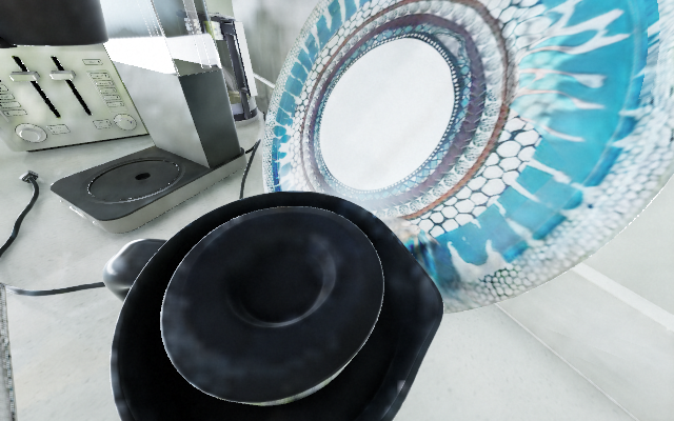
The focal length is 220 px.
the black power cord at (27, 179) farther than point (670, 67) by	249 mm
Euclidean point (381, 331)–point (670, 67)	220 mm
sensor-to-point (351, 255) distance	112 mm
